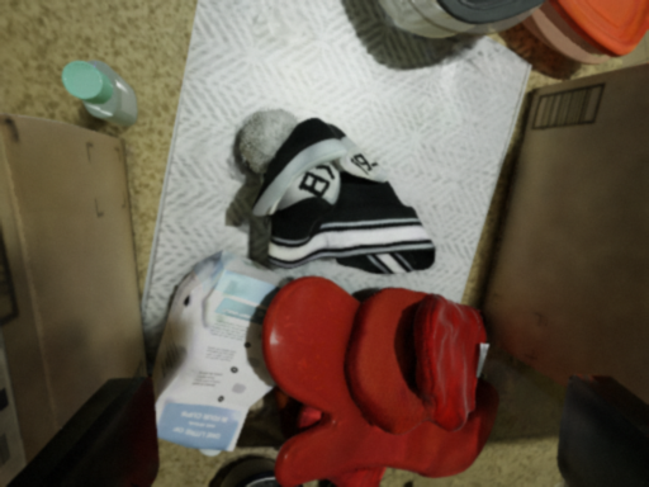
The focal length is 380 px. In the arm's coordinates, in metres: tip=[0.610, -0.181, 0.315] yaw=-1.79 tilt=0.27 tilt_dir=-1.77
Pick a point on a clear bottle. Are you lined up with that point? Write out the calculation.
Clear bottle: at (122, 95)
Where the gripper would land: (246, 211)
Offset right in the picture ≈ -0.093 m
Offset up in the picture ≈ 0.098 m
Picture right, in the arm's axes = (cos(yaw), sin(yaw)) = (cos(-1.79), sin(-1.79)) = (-0.217, -0.976)
Picture up, in the arm's axes = (-sin(yaw), cos(yaw)) = (0.976, -0.217)
Move = offset right · picture right + offset up · picture up = -0.093 · (-0.217, -0.976) + 0.098 · (0.976, -0.217) = (0.116, 0.070) m
Goal = tip + move = (0.610, -0.181) + (0.116, 0.070) = (0.726, -0.111) m
Length of the move = √(0.116² + 0.070²) = 0.135 m
Lined up (within 0.02 m)? 0.135 ≥ 0.02, so no
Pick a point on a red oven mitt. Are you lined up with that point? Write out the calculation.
Red oven mitt: at (402, 345)
Where the gripper would land: (246, 211)
Offset right in the picture ≈ 0.141 m
Offset up in the picture ≈ -0.128 m
Picture right, in the arm's axes = (cos(yaw), sin(yaw)) = (cos(-1.79), sin(-1.79)) = (-0.217, -0.976)
Picture up, in the arm's axes = (-sin(yaw), cos(yaw)) = (0.976, -0.217)
Move = offset right · picture right + offset up · picture up = 0.141 · (-0.217, -0.976) + (-0.128) · (0.976, -0.217) = (-0.156, -0.110) m
Goal = tip + move = (0.610, -0.181) + (-0.156, -0.110) = (0.454, -0.291) m
Length of the move = √((-0.156)² + (-0.110)²) = 0.191 m
Lined up (within 0.02 m)? 0.191 ≥ 0.02, so no
